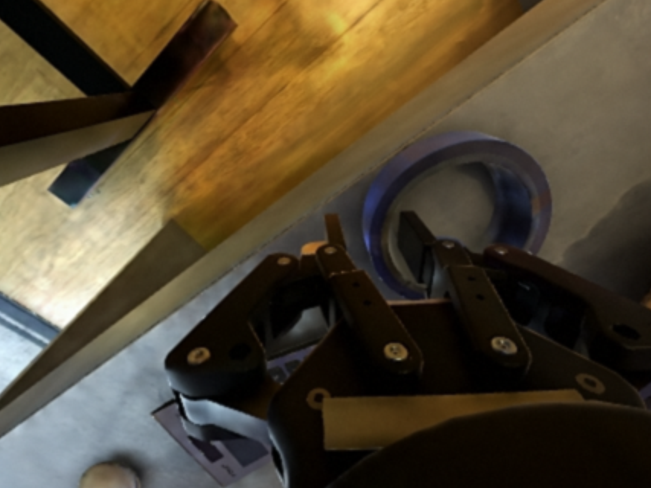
- I need the actual distance from the spot at pixel (66, 403) to the blue tape roll @ (445, 150), not the on-screen one.
- 316 millimetres.
- I need the actual distance from the spot at pixel (494, 182) to the spot at pixel (73, 261), not the on-screen one.
- 1242 millimetres.
- I need the actual distance from the spot at pixel (336, 148) to the spot at pixel (63, 298), not the on-screen one.
- 1044 millimetres.
- I need the actual distance from the spot at pixel (506, 206) to the spot at pixel (273, 154), not the on-screen one.
- 802 millimetres.
- What distance is the spot at pixel (494, 182) from the camera at?
- 180 millimetres.
